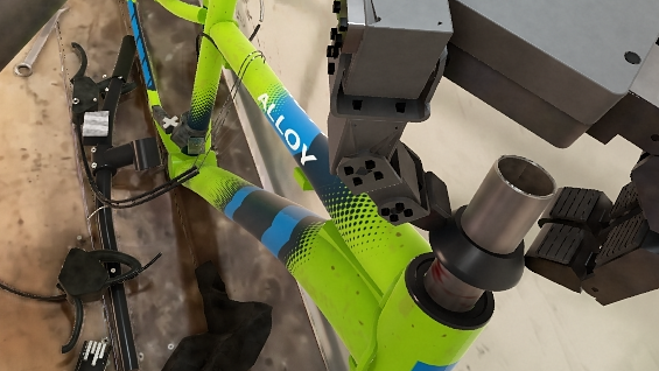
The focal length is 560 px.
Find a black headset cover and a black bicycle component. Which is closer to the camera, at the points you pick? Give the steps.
Black headset cover: at (496, 271), depth ~ 25.8 cm
Black bicycle component: at (79, 267), depth ~ 76.5 cm
Depths: 25.8 < 76.5
Closer to the camera: black headset cover
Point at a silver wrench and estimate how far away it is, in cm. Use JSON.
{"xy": [34, 55], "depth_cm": 99.4}
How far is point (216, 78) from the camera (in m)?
0.781
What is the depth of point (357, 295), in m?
0.347
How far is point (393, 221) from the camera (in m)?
0.251
